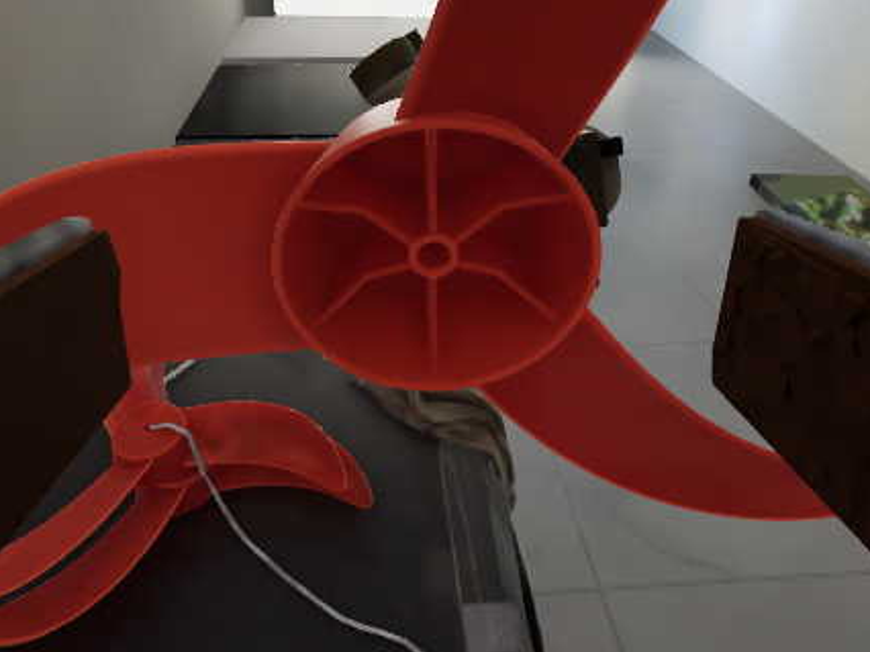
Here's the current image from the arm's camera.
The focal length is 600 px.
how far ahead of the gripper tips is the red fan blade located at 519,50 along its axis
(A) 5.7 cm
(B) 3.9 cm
A
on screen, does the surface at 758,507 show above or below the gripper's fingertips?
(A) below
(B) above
A
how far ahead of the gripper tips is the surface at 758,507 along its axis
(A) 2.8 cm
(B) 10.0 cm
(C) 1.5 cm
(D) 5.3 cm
B
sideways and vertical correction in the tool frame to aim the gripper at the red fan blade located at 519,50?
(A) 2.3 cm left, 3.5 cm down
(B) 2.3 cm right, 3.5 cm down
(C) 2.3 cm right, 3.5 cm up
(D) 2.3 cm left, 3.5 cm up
C
